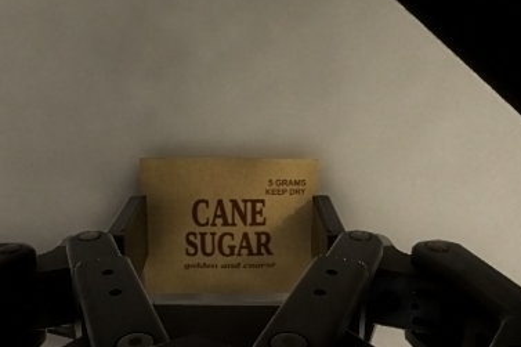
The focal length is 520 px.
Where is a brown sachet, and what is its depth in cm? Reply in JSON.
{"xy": [264, 201], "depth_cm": 17.5}
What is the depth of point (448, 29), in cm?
100.2
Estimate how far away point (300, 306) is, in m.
0.096
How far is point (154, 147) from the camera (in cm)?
17.6
